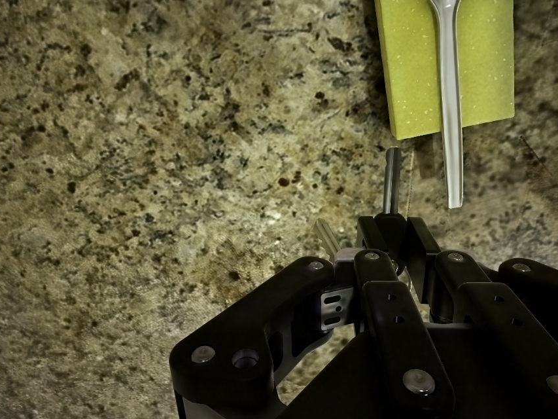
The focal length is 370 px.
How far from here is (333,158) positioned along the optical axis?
0.819 ft

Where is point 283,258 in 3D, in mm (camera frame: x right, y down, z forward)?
(4, 38, 283)

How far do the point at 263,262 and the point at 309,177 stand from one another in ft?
0.26

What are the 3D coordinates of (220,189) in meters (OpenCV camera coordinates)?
(-0.042, -0.014, 0.268)

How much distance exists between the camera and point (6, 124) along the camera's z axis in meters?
0.27

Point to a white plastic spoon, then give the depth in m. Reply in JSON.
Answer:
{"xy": [451, 137], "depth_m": 0.215}

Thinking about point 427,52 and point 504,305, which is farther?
point 427,52

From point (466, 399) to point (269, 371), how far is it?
0.04 metres

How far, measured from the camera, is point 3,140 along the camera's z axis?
0.27 m

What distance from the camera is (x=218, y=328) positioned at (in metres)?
0.09

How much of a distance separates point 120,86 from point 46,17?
0.190 ft

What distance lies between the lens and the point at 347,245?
0.27 metres

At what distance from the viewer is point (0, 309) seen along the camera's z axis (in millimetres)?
335

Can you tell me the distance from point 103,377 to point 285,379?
171 mm

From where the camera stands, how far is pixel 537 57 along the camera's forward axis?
21.3cm

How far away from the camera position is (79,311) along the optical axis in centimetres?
32.5

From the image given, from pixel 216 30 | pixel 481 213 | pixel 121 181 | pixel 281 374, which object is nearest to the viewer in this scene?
pixel 281 374

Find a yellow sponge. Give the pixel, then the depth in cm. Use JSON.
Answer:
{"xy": [404, 90], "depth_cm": 21.0}

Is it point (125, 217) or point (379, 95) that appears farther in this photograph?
point (125, 217)
